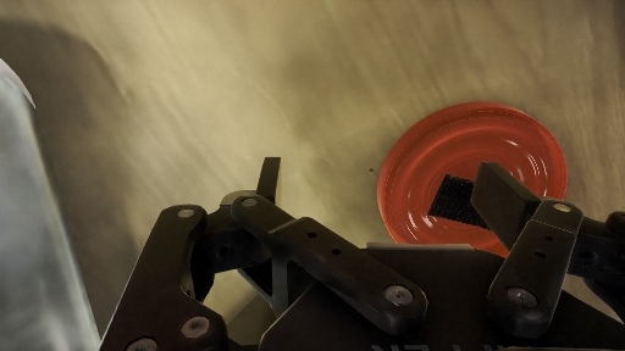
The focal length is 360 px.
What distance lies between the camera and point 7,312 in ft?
0.54

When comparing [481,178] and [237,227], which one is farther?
[481,178]

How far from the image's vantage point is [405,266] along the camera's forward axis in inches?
3.66

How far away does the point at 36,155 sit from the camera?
146mm

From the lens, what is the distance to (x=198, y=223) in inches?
4.07

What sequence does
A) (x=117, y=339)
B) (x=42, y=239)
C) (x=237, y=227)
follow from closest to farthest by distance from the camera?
1. (x=117, y=339)
2. (x=237, y=227)
3. (x=42, y=239)

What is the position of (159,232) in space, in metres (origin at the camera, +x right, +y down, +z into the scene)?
(-0.042, 0.016, 0.099)

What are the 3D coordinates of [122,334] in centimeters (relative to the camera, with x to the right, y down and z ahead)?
(-3.6, 3.0, 6.9)

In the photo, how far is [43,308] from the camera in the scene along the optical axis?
6.84 inches

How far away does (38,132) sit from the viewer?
14.2 cm

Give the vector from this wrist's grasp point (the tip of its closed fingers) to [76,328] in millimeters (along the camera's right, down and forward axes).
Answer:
(-153, 85, 16)

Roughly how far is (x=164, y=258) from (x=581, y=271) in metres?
0.13

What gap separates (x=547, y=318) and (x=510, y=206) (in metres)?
0.07

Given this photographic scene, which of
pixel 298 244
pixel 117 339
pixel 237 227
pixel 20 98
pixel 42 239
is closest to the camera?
pixel 117 339

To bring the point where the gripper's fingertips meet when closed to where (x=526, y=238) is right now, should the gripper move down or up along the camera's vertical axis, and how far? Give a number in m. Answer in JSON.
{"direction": "down", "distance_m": 0.021}

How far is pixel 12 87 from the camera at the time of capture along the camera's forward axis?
135mm

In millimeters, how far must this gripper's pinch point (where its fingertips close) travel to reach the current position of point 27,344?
189

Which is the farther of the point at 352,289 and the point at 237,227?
the point at 237,227

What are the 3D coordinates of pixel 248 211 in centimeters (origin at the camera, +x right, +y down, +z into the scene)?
(-1.9, 1.1, 10.9)

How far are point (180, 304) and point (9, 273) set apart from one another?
0.438ft

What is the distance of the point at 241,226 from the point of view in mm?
111

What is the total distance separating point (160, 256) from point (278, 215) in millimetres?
34

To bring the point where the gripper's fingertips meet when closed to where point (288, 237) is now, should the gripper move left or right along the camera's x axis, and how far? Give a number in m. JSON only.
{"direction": "left", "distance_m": 0.036}

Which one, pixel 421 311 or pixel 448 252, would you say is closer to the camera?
pixel 421 311

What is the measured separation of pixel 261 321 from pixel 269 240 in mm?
105

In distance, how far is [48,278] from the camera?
6.67 inches
